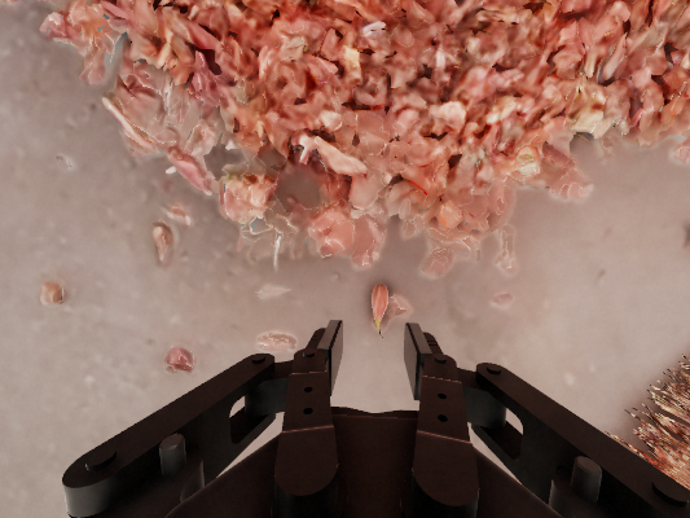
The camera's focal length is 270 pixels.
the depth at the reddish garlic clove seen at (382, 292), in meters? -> 0.189 m.
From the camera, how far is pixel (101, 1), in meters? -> I'd say 0.181 m.
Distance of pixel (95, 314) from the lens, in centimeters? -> The depth is 22.8 cm.
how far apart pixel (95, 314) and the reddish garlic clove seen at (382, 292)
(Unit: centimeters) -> Roughly 22.4 cm.
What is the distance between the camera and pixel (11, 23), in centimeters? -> Somewhere near 20.0 cm.
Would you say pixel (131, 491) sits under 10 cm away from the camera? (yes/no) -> Yes
